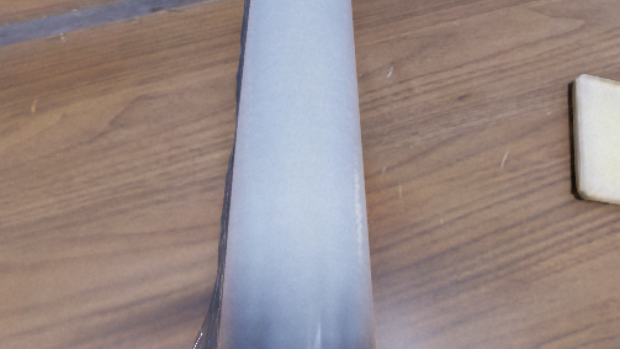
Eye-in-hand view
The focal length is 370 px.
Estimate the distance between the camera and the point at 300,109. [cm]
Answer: I'd estimate 11.5 centimeters.
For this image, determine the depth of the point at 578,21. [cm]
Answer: 27.2 centimeters, roughly.
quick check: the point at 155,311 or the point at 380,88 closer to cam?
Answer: It's the point at 155,311.
